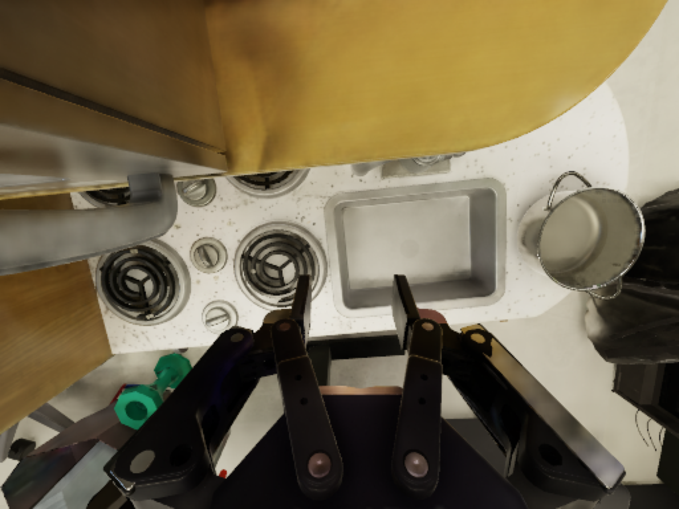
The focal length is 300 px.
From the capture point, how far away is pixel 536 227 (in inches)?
14.88

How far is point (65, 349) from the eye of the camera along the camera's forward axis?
0.393m

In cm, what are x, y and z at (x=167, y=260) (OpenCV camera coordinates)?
(-24.4, 0.8, 42.7)

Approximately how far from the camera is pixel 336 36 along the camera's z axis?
16.2cm

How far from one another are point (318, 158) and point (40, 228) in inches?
4.91

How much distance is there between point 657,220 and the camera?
852 millimetres

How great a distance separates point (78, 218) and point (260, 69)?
0.120 m

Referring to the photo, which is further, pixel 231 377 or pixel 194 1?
pixel 194 1

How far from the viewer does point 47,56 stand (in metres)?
0.069

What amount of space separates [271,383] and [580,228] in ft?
3.411

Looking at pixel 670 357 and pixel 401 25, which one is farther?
pixel 670 357

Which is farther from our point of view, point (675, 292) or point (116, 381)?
point (116, 381)

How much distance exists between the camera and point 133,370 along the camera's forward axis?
110.1cm

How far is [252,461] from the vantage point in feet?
0.275

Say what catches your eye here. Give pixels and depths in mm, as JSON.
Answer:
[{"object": "hob knob", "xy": [204, 252], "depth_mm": 418}, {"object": "silver pot", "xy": [600, 232], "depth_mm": 420}]

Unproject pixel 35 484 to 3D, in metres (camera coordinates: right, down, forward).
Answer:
(-0.952, 0.719, 0.940)

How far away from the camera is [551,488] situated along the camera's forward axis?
81mm

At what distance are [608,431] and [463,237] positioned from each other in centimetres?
125.3
